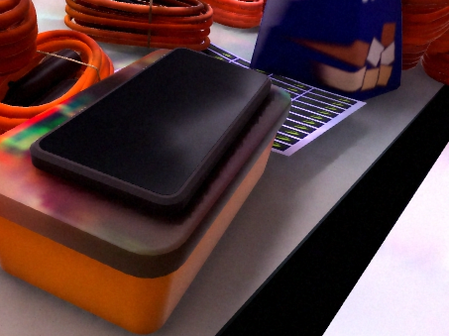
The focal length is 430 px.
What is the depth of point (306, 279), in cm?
125.8
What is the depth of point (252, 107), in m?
0.250
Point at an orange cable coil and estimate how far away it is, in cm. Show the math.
Position in the image: (185, 13)
Edges: (66, 4), (212, 22)
Apparent size = sqrt((212 - 66)**2 + (22 - 4)**2) = 147 px
Real size ~ 14.4 cm
Distance from the camera = focal length * real size / apparent size = 430 * 14.4 / 147 = 42.1 cm
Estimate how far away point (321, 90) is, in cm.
43.0
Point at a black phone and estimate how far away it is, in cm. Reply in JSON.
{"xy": [125, 142], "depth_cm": 19.7}
